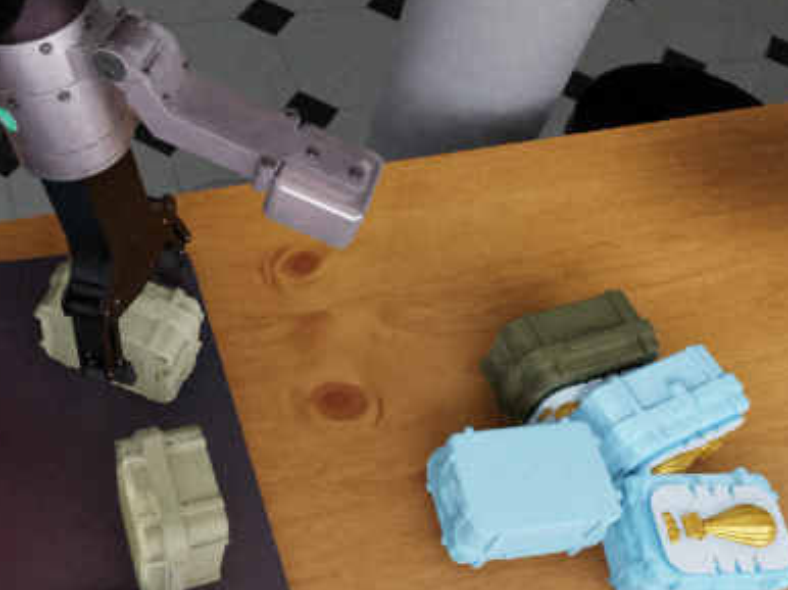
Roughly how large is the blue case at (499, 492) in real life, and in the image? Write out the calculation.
True size ≈ 10.1 cm
Edge pixels: (434, 501), (610, 479)
Size in pixels = √((610 − 434)² + (501 − 479)²) = 177 px
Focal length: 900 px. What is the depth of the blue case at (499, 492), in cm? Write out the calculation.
Distance from the camera = focal length × true size ÷ size in pixels = 900 × 10.1 ÷ 177 = 51.4 cm
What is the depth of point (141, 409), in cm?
56.2
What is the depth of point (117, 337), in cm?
48.9
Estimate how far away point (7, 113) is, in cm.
38.4
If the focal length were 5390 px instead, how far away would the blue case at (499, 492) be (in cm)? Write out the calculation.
Distance from the camera = focal length × true size ÷ size in pixels = 5390 × 10.1 ÷ 177 = 307.6 cm
